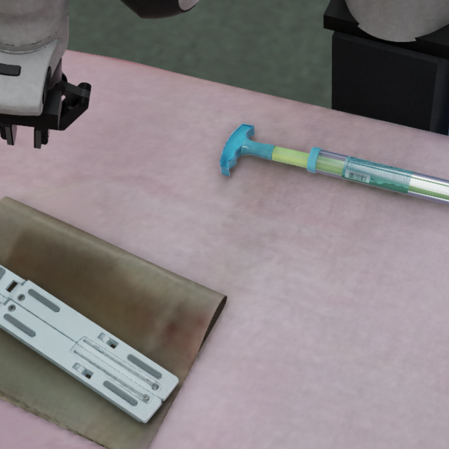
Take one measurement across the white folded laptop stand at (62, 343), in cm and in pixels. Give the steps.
Physical size ≈ 6.3 cm
Edge pixels: (50, 362), (82, 314)
Size in pixels = √((82 − 50)² + (362 − 314)²) = 58 px
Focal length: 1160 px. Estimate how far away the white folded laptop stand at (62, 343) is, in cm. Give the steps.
Distance from the camera = focal length × physical size / size in pixels = 1160 × 6.3 / 58 = 126.0 cm
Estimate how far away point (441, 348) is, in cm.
124.5
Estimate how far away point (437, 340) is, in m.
1.250
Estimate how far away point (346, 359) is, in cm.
124.7
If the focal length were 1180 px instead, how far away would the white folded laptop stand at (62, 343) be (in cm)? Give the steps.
Distance from the camera = focal length × physical size / size in pixels = 1180 × 6.3 / 58 = 128.2 cm
